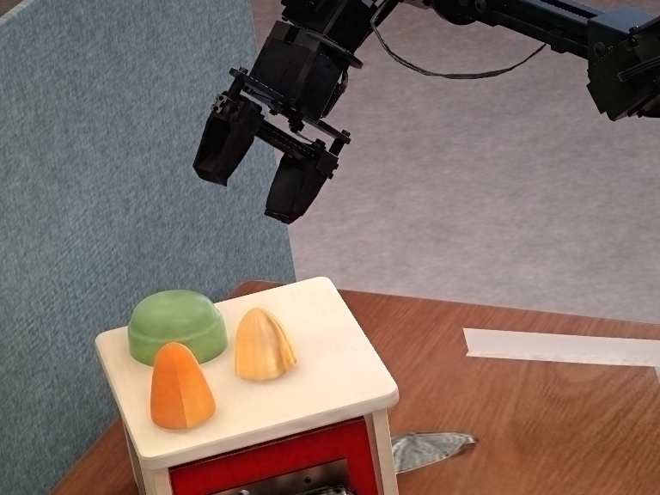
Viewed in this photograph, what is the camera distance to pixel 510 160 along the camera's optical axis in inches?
125.37

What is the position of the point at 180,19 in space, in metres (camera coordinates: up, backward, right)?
(0.152, -1.499, -0.099)

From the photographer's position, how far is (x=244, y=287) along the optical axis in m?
1.576

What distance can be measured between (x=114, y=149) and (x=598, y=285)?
1484mm

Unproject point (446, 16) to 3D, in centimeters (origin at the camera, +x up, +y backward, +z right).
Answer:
(12.8, -125.2, 6.5)

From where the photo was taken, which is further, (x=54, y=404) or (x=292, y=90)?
(x=54, y=404)

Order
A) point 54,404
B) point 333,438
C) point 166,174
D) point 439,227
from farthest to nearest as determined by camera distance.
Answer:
point 439,227, point 166,174, point 54,404, point 333,438

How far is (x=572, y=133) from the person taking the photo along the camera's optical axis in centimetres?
323.2

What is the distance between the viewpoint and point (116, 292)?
1.456m

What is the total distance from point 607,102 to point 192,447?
0.973 ft

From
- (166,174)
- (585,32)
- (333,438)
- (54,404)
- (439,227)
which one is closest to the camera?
(585,32)

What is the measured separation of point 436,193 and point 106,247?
171.1 cm

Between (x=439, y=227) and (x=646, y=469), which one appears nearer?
(x=646, y=469)

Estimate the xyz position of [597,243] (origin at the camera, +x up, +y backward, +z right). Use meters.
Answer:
(0.005, -2.936, 0.349)

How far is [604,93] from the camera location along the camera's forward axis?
3.640ft

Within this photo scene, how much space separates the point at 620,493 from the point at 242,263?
1.343 feet

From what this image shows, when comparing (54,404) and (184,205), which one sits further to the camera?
(184,205)

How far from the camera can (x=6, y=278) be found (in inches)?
52.78

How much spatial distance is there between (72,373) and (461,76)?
341 mm

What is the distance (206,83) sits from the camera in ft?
5.048

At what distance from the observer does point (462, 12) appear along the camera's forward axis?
1248mm

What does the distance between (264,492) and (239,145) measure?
0.196 m

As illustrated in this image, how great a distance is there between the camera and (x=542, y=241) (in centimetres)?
296.0
